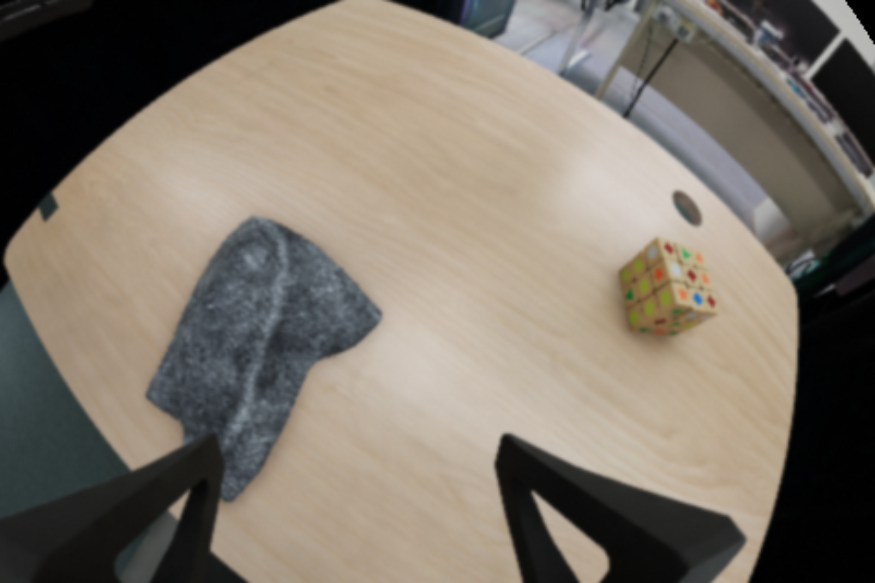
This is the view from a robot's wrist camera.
1. What move in the plane normal to the approach direction makes the tool tip face the wooden puzzle cube head-on? Use inches. Reply in plain English.
Translate 8.5 in right and 1.0 in up.
2. Distance and direction, both horizontal and vertical, from the gripper's aim to the point at [467, 154]? Use inches. Reply in plain English.
Translate 3.8 in right and 4.1 in up.
3. Fingertips: closer than 4 in to the grey cloth at [270, 279]?
Nope.
4. alignment move for the point at [576, 559]? Use inches. Reply in plain English.
Translate 5.3 in right and 5.7 in down.
5. how much further forward from the jaw tips to the wooden puzzle cube
Use inches. Reply in plain English.
Roughly 4.2 in ahead of the tips.
6. how far left or right do the fingers have to go to be in line with the point at [235, 288]
Use inches. Reply in plain English.
From here, 2.9 in left.
